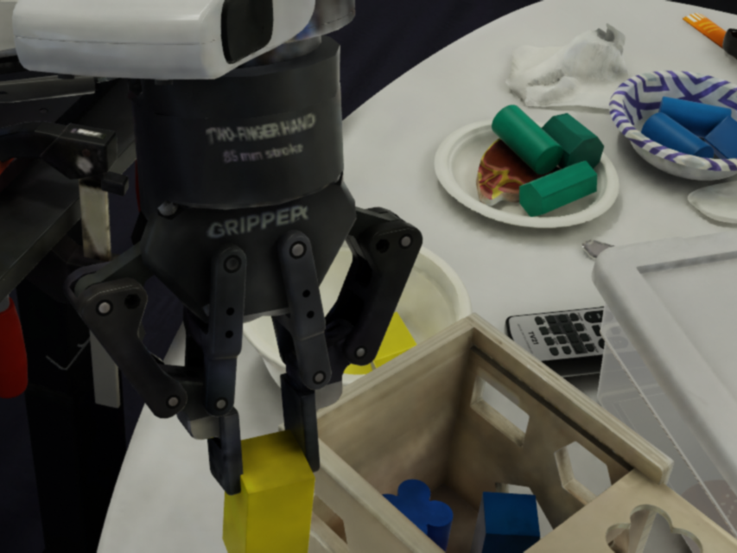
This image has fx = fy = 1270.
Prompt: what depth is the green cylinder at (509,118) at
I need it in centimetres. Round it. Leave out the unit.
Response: 104

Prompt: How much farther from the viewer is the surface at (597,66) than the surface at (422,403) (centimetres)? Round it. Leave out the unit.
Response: 48

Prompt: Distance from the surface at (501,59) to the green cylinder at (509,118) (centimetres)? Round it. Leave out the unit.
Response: 18

